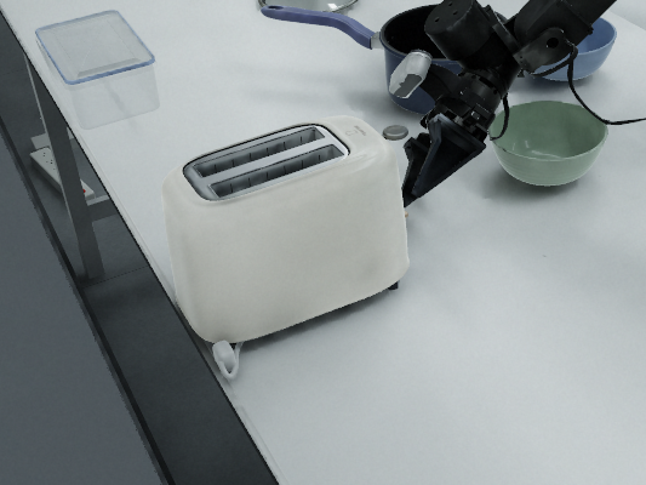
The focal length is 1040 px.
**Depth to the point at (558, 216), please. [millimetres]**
~1146 millimeters.

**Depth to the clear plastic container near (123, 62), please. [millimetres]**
~1370 millimeters.

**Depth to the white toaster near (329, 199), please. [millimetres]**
~958 millimeters.

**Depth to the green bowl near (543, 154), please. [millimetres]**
~1237 millimeters.

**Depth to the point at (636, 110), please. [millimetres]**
~1312 millimeters.

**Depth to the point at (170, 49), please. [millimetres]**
~1572 millimeters.

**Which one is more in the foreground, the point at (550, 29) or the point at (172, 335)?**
The point at (550, 29).

